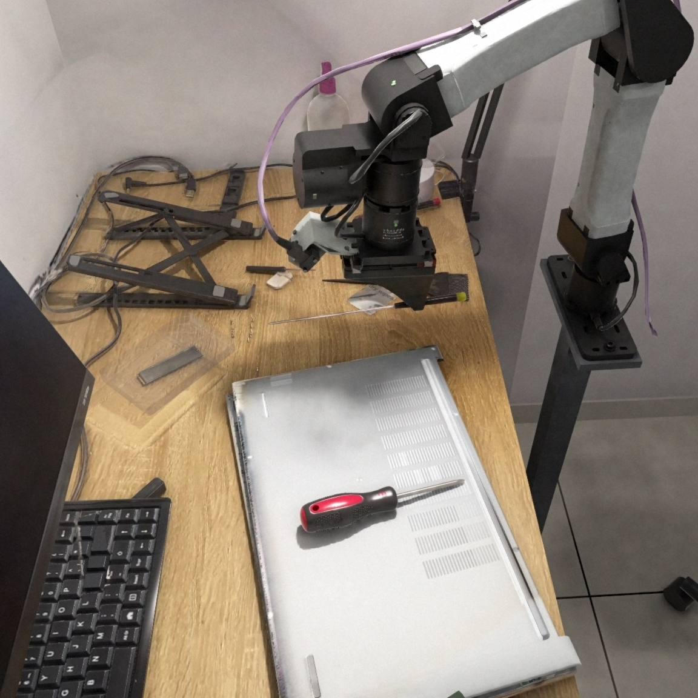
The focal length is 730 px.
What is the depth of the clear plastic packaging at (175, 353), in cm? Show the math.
Real size ~ 14.5 cm
Edge pixels: (121, 395), (212, 326)
Apparent size = sqrt((212 - 121)**2 + (395 - 326)**2) = 114 px
Distance = focal length * real size / apparent size = 730 * 14.5 / 114 = 92.9 cm
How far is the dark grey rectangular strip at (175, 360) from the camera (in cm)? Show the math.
Real size ~ 7.8 cm
Edge pixels: (139, 379), (198, 350)
Apparent size = sqrt((198 - 139)**2 + (379 - 350)**2) = 66 px
Distance = focal length * real size / apparent size = 730 * 7.8 / 66 = 86.3 cm
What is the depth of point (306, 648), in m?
0.625
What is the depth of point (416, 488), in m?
0.744
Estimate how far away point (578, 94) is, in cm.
120.1
